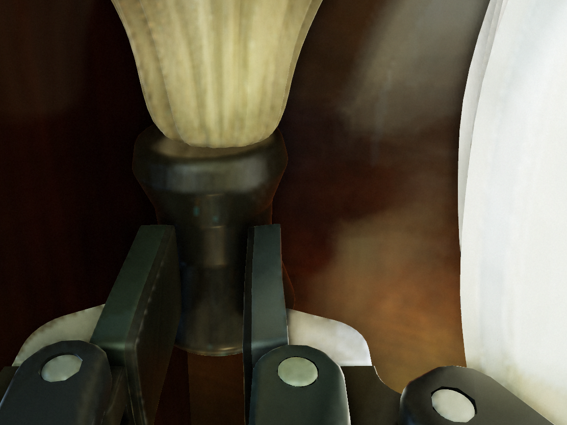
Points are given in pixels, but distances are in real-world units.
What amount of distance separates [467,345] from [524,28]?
44mm

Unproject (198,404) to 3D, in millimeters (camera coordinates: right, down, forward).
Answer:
(-28, 63, 177)

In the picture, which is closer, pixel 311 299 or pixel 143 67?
pixel 143 67

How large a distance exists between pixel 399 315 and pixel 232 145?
63 mm

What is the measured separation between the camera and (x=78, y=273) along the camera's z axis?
119 millimetres

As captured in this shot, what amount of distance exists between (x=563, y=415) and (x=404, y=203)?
5.9 cm

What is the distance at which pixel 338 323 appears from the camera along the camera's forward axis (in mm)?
88

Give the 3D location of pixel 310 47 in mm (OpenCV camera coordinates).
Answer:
(6, -37, 122)

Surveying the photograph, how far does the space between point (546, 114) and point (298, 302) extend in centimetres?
9.5

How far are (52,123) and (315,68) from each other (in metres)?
0.057

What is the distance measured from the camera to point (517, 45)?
64 mm

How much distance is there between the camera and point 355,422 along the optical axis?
0.070m

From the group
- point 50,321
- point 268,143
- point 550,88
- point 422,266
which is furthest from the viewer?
point 422,266

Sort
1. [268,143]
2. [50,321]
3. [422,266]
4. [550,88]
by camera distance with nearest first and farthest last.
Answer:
[550,88] → [50,321] → [268,143] → [422,266]

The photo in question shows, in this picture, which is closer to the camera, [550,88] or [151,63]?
[550,88]

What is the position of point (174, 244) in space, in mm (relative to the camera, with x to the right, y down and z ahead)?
(-22, 7, 109)

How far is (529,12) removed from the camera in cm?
6.3

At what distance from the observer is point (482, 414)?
64 mm

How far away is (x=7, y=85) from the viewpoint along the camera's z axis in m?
0.095

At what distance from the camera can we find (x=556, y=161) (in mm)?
64

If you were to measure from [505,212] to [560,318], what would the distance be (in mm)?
16

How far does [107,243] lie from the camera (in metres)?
0.126

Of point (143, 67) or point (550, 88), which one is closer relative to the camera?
point (550, 88)
